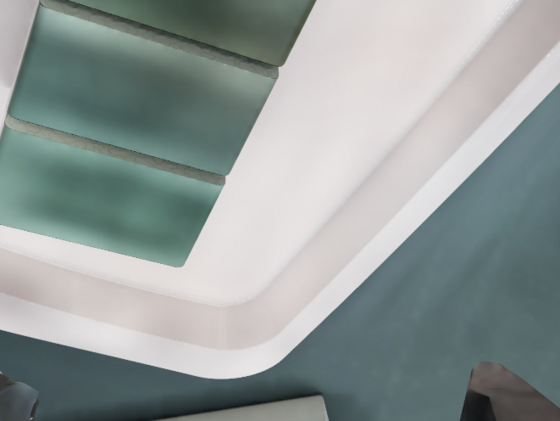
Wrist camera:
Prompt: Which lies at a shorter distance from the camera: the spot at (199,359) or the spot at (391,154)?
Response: spot at (391,154)

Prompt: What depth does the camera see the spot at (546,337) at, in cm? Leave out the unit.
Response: 25.9

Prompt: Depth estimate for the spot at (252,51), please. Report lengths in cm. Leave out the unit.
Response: 14.3

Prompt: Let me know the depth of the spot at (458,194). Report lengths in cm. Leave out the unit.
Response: 22.1

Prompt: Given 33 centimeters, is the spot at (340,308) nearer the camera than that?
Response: yes

